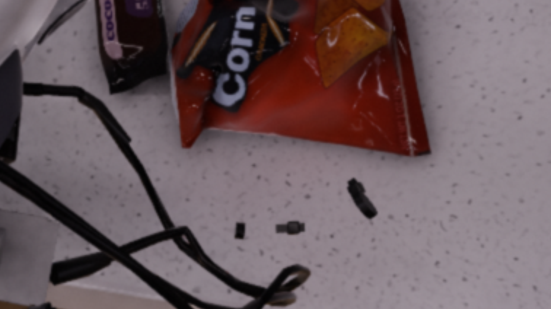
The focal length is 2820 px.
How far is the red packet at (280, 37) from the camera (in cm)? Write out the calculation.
Physical size ≈ 12.1 cm
Endpoints: (172, 45), (406, 29)
Size in pixels = √((406 - 172)² + (45 - 29)²) = 235 px
Depth = focal length · physical size / size in pixels = 2820 · 12.1 / 235 = 145.2 cm
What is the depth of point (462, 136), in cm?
144.8
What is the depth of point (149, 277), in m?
1.069
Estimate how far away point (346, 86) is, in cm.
142.7
